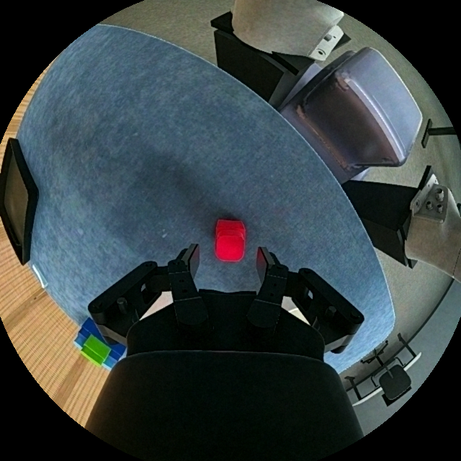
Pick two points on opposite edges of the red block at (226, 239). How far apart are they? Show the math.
Real size ≈ 2.8 cm
Endpoints: (216, 239), (244, 241)
Apparent size = √((244 − 216)² + (241 − 239)²) = 28 px
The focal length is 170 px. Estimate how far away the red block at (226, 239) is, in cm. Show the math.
Depth = focal length × real size ÷ apparent size = 170 × 2.8 ÷ 28 = 17.0 cm
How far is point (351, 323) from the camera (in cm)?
5.6
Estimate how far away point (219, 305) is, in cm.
7.4
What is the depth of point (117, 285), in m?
0.076
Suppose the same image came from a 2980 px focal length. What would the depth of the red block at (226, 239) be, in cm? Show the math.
Depth = focal length × real size ÷ apparent size = 2980 × 2.8 ÷ 28 = 298.0 cm
